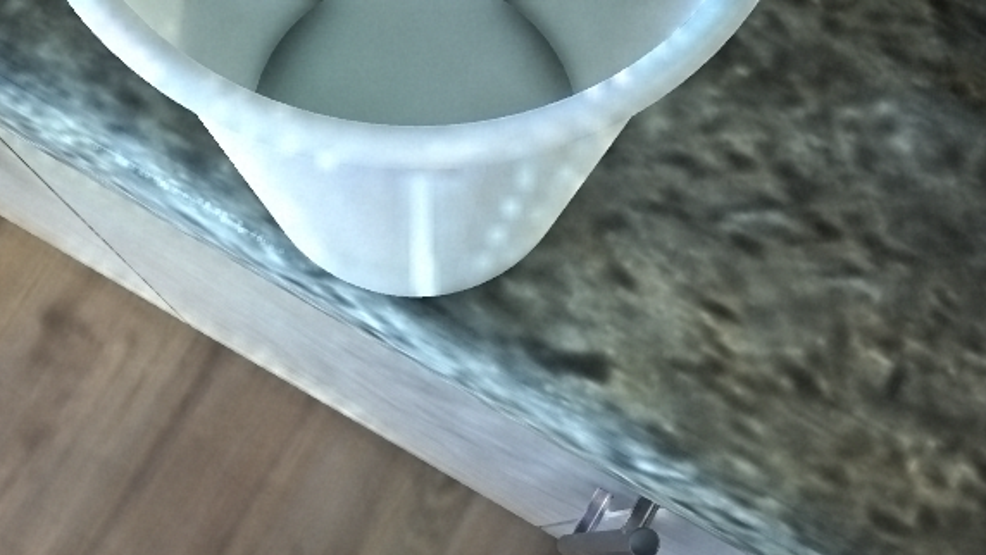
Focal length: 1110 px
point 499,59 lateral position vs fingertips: Left: 1 centimetre.
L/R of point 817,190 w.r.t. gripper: Right.
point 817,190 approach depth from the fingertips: 12 centimetres.
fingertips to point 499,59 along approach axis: 13 centimetres.
